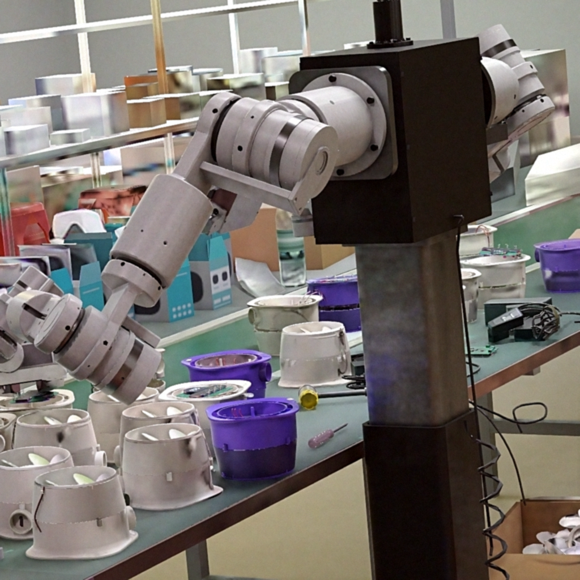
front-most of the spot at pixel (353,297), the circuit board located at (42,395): the circuit board located at (42,395)
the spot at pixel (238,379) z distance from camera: 3.73 m
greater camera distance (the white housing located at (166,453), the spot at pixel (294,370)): the spot at pixel (294,370)
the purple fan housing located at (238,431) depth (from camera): 3.30 m
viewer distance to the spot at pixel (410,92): 3.22 m
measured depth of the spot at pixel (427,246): 3.32 m
